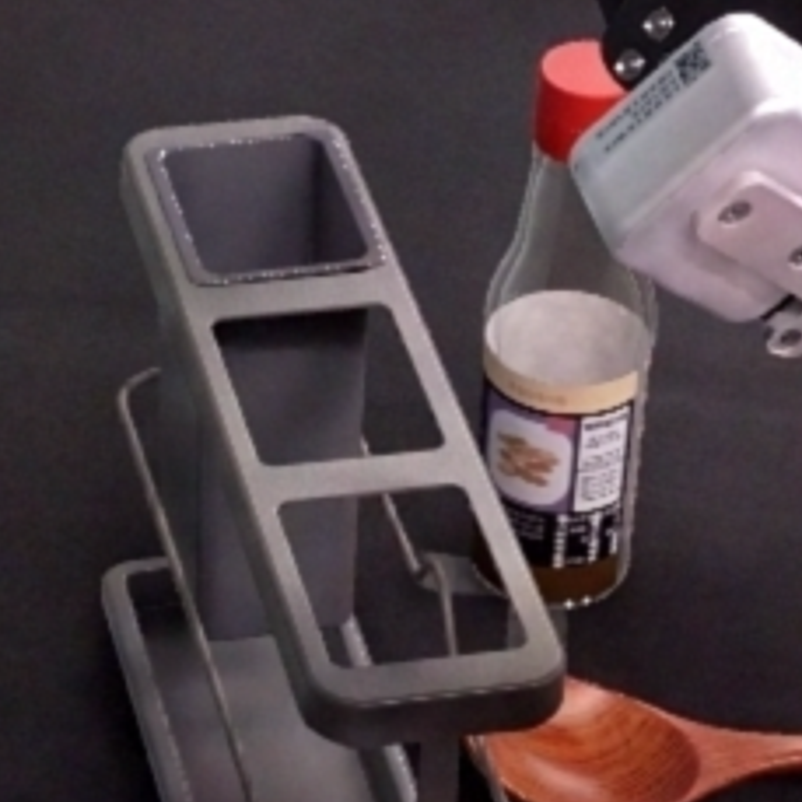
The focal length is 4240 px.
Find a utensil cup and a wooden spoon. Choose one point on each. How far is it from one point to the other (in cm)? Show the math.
Utensil cup: at (264, 232), depth: about 112.3 cm
Wooden spoon: at (593, 737), depth: about 116.0 cm
Offset across the image: about 16.3 cm
Depth offset = 116.0 - 112.3 = 3.7 cm
Straight-line distance = sqrt(offset across the image^2 + depth offset^2) = sqrt(16.3^2 + 3.7^2) = 16.7 cm
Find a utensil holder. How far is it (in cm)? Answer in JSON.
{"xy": [422, 716], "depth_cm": 93.6}
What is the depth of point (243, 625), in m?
1.129
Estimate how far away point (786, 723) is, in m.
1.174
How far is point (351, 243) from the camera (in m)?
1.083
